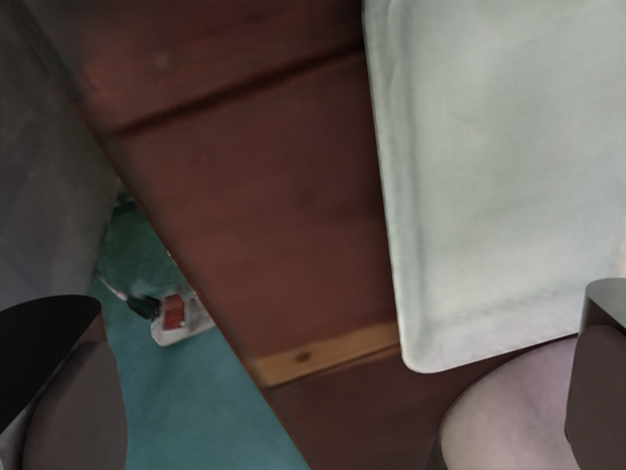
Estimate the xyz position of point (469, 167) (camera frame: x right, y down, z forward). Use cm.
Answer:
(6.9, -2.9, 20.9)

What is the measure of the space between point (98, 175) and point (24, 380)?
2.286 ft

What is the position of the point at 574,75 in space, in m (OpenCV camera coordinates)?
(0.106, -0.064, 0.192)

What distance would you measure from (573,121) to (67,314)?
0.206m

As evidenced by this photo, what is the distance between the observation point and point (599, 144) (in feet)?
0.704

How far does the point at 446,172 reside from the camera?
208mm

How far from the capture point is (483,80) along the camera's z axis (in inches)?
7.29

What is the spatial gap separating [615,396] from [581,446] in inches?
0.69

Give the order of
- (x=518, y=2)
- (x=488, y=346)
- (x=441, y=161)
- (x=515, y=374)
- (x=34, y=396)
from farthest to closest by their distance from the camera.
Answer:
(x=515, y=374), (x=488, y=346), (x=441, y=161), (x=518, y=2), (x=34, y=396)

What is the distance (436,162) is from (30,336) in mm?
166

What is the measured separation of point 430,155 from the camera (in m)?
0.201

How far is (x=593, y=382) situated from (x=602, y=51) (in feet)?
0.514

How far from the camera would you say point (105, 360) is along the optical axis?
0.281 ft

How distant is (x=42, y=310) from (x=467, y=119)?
16.7cm

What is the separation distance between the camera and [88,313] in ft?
0.297

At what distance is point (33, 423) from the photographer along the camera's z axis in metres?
0.064

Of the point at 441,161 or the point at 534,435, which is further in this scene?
the point at 534,435

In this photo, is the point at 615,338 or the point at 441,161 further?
the point at 441,161

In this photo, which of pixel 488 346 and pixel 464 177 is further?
pixel 488 346

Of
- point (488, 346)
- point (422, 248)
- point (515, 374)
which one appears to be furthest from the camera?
point (515, 374)

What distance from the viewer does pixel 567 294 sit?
0.270 meters

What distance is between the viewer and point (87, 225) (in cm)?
61.8

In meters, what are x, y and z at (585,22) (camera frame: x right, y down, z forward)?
(0.103, -0.080, 0.179)
